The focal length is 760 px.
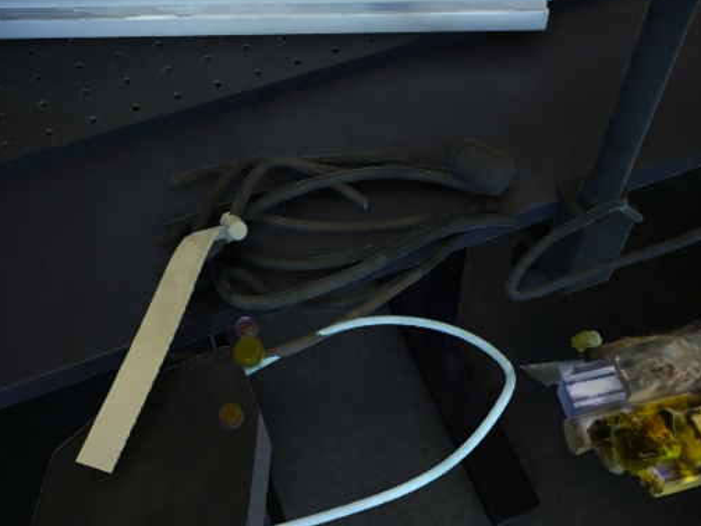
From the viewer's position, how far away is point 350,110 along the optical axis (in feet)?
1.522

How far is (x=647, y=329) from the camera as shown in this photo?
46.69 inches

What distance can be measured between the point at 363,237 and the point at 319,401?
0.773m

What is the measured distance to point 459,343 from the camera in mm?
1190

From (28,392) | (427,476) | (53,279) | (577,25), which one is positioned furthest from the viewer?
(577,25)

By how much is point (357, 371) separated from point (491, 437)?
228 millimetres

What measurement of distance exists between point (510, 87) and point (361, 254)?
161 millimetres

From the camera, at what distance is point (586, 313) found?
47.56 inches

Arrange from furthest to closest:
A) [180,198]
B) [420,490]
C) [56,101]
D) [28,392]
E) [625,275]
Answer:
[625,275]
[420,490]
[56,101]
[180,198]
[28,392]

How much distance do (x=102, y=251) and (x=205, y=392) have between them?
0.113 metres

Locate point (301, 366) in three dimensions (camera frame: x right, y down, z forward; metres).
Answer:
(-0.075, 0.160, 1.183)

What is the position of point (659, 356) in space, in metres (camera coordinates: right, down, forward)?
(0.338, 0.102, 0.819)

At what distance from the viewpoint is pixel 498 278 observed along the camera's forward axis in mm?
1252

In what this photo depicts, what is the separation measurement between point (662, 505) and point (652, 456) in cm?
37.8

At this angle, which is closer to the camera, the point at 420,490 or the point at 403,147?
the point at 403,147

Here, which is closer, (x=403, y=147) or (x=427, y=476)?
(x=427, y=476)

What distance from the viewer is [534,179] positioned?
42.8 centimetres

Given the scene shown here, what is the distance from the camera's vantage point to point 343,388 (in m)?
1.159

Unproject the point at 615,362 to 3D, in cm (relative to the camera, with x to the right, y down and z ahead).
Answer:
(29.3, 11.0, 83.4)

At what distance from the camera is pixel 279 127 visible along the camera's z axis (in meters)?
0.459

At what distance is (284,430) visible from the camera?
3.697 ft

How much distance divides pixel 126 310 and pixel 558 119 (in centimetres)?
27.1

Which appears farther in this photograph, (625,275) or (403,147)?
(625,275)
